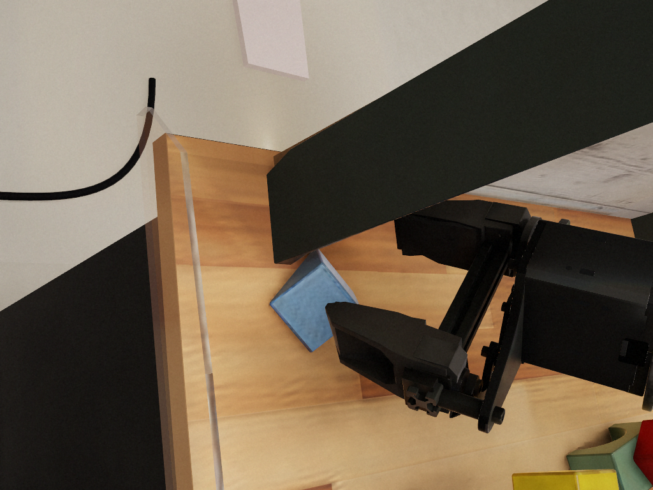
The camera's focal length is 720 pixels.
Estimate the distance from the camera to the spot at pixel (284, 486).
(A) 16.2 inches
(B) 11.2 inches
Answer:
B
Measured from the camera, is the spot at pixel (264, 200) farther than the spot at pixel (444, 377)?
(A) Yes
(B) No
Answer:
A
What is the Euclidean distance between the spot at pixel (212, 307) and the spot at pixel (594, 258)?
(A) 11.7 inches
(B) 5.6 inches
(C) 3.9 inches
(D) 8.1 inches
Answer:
B
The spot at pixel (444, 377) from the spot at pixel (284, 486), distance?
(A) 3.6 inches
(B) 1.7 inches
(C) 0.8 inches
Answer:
A
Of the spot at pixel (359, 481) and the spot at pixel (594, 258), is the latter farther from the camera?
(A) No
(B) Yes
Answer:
A
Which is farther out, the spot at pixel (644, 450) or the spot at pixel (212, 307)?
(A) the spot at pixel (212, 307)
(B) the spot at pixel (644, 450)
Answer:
B
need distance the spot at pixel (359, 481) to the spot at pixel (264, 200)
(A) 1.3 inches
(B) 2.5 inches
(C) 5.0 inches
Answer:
C
